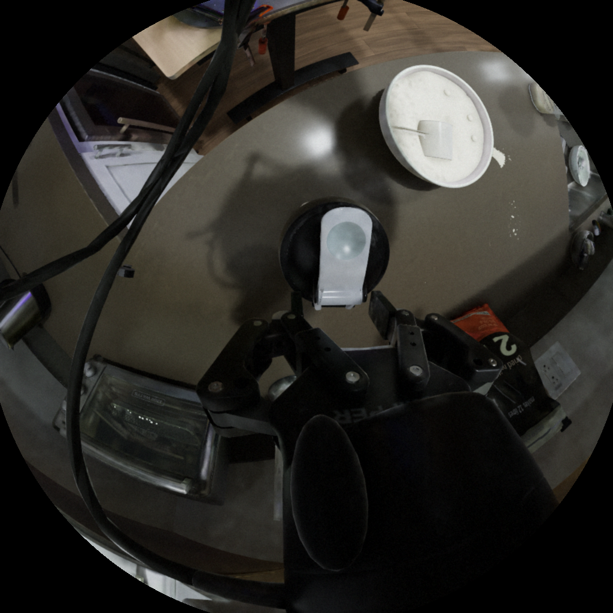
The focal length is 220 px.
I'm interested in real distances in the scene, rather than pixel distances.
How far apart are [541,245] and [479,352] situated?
55.5 centimetres

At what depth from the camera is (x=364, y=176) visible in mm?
259

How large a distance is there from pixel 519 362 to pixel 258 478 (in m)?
0.719

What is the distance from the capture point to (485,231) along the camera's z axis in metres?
0.296

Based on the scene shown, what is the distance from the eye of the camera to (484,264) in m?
0.334

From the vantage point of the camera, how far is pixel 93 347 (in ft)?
1.386

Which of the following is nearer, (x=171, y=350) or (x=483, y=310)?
(x=483, y=310)

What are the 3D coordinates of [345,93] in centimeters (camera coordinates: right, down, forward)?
(5.1, -27.7, 19.0)

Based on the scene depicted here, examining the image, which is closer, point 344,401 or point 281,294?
point 344,401

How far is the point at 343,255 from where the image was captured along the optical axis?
14.5cm

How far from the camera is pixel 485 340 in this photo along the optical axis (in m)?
0.307

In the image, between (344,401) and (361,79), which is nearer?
(344,401)

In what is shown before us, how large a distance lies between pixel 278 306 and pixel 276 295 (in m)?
0.021

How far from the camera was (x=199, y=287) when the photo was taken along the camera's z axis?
13.47 inches

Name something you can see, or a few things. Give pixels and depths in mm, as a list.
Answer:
- white bowl [489,151]: 167 mm
- white scoop [440,142]: 172 mm
- black shaker lid [330,229]: 134 mm

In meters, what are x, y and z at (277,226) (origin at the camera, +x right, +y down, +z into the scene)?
(-0.041, -0.112, 0.296)

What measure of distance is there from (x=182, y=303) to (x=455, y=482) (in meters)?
0.420

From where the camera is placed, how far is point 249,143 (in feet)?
0.745
